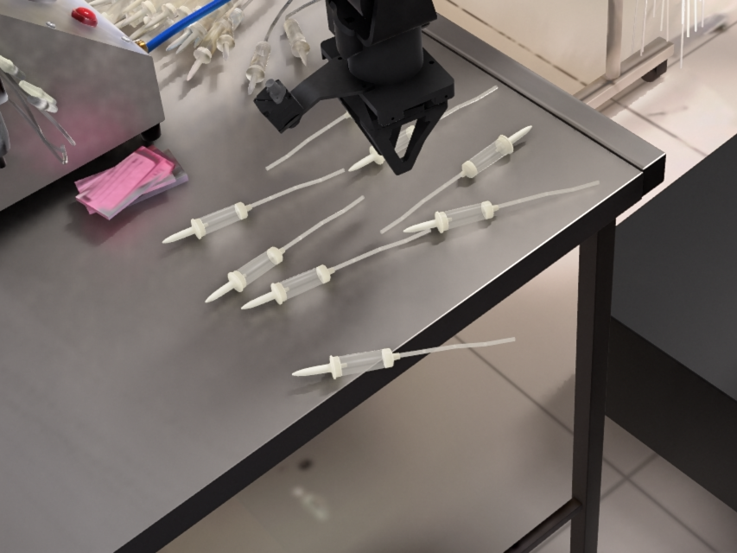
Estimate the camera's range to the spot at (594, 193). In cm, please. Round it. Number only. 112
Which has the larger distance to the camera, the spot at (118, 376) or the spot at (714, 270)? spot at (714, 270)
What's the distance from my viewpoint to the spot at (342, 96), in cm? Round it. Number only. 101
I'd like the distance from the camera to the spot at (0, 262). In cm, please. Round it. Number only. 114
Do you think the spot at (709, 373) or the spot at (323, 146) is closer to the camera? spot at (323, 146)
